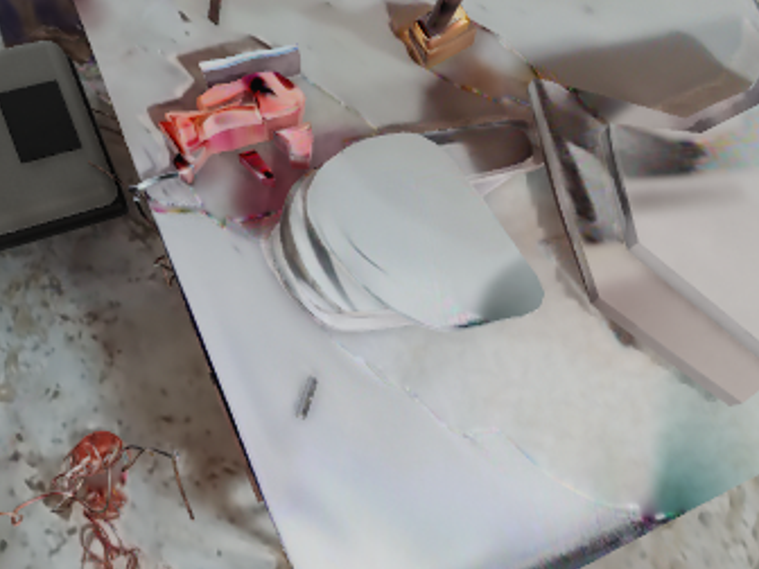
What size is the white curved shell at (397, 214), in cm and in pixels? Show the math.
Physical size ≈ 34.1 cm
Opposite edges: (345, 149), (485, 324)
Size in pixels = √((485 - 345)² + (324 - 149)²) = 224 px
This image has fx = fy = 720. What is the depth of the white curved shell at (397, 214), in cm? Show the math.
Depth = focal length × physical size / size in pixels = 720 × 34.1 / 224 = 109.6 cm
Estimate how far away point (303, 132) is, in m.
1.101
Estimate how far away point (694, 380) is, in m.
1.186
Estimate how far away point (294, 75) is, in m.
1.177
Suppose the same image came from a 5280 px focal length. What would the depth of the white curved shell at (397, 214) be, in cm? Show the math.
Depth = focal length × physical size / size in pixels = 5280 × 34.1 / 224 = 803.8 cm
